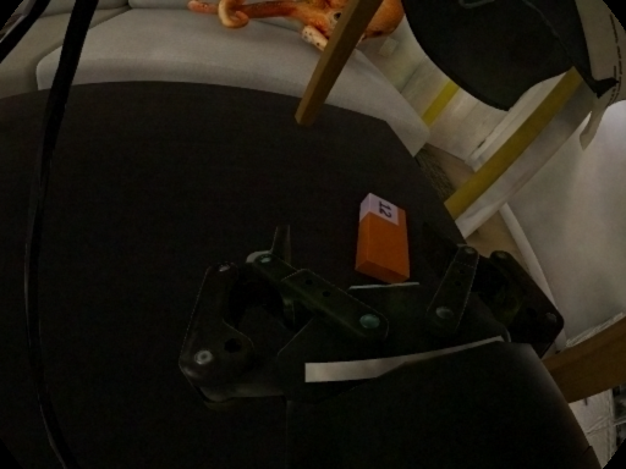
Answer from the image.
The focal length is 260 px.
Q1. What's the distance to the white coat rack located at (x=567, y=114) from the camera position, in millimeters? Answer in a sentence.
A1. The white coat rack located at (x=567, y=114) has a depth from the camera of 211 mm.

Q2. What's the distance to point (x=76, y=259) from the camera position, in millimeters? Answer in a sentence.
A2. Point (x=76, y=259) has a depth from the camera of 140 mm.

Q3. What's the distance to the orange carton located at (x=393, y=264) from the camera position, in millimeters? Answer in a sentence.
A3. The orange carton located at (x=393, y=264) has a depth from the camera of 239 mm.

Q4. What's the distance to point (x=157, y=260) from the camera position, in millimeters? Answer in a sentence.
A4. Point (x=157, y=260) has a depth from the camera of 173 mm.

